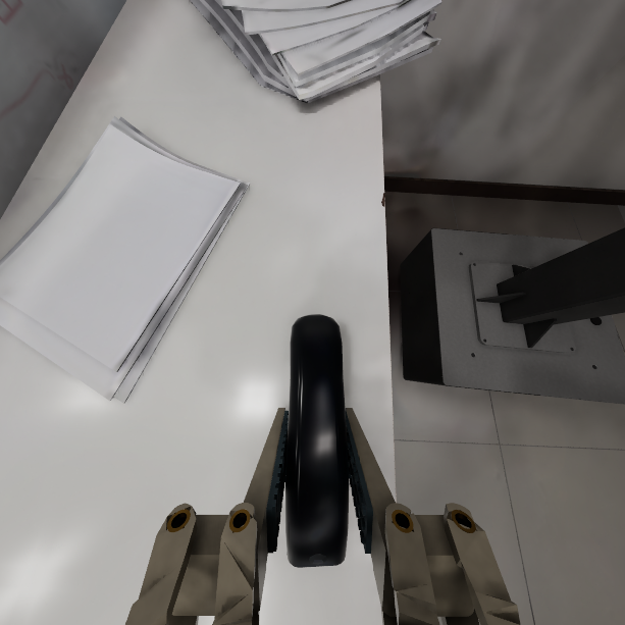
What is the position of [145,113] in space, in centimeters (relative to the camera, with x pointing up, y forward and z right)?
(24.8, 24.3, -20.9)

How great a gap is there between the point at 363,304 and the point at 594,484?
1.281 metres

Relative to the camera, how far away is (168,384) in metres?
0.166

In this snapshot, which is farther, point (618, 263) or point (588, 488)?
point (588, 488)

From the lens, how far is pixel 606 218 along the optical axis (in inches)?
41.55

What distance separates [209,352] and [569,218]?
173.1 centimetres

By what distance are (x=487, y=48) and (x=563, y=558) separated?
5.314ft

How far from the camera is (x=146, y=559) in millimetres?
138

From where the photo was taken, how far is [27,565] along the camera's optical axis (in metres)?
0.136

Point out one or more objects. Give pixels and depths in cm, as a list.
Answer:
- paper sheets (34, 333): 16.9 cm
- black stapler (324, 411): 9.8 cm

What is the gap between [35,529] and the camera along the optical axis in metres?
0.141

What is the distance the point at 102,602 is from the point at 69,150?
0.412 metres

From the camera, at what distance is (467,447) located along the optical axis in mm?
784

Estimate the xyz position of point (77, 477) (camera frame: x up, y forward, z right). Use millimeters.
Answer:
(-120, 149, -172)

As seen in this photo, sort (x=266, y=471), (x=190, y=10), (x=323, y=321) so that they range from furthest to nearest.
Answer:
1. (x=190, y=10)
2. (x=323, y=321)
3. (x=266, y=471)

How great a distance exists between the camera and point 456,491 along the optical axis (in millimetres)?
748

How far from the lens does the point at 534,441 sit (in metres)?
0.793

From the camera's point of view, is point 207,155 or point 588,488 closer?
point 207,155
